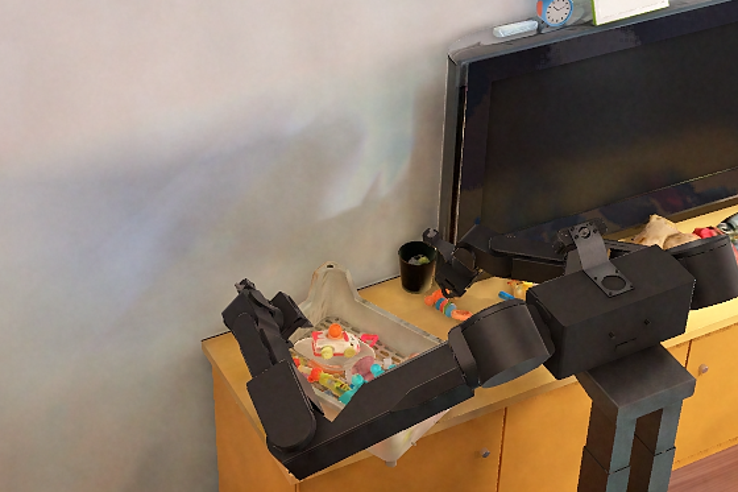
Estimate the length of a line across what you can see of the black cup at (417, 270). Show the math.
True span ≈ 11.2 cm
Endpoints: (417, 241), (417, 293)
Apparent span = 293 - 241 = 52 px
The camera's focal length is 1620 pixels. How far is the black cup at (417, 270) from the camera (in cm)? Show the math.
Distance = focal length * true span / apparent span = 1620 * 11.2 / 52 = 348.9 cm
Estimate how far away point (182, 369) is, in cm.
333.6
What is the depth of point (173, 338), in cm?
327.0
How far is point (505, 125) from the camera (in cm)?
323.8
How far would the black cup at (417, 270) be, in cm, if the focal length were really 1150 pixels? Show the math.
Distance = focal length * true span / apparent span = 1150 * 11.2 / 52 = 247.7 cm
